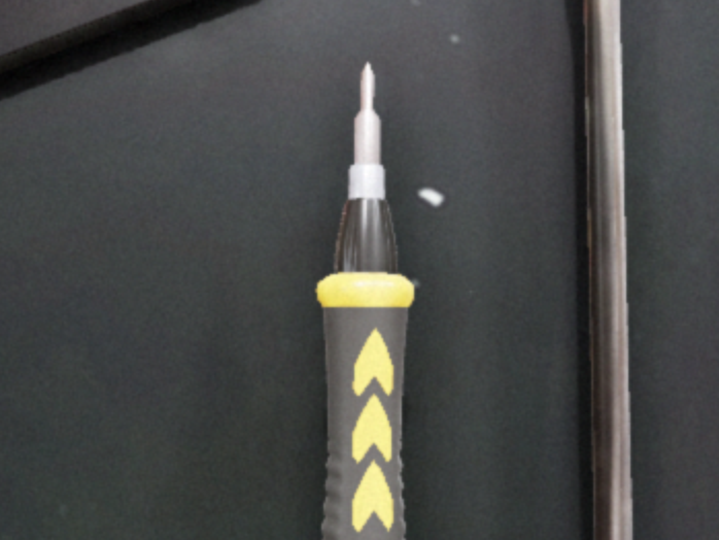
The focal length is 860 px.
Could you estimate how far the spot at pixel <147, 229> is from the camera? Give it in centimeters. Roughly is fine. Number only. 16
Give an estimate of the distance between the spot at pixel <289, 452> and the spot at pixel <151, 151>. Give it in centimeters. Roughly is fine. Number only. 6
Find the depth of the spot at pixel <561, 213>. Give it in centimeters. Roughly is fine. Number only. 15
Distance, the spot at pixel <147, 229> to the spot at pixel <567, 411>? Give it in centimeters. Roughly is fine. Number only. 8
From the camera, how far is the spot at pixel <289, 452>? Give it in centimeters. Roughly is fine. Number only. 15
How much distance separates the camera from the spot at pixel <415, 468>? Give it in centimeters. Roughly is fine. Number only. 15
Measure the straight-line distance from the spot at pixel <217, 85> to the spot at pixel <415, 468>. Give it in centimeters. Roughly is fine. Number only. 8
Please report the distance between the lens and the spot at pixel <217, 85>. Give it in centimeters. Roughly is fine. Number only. 16
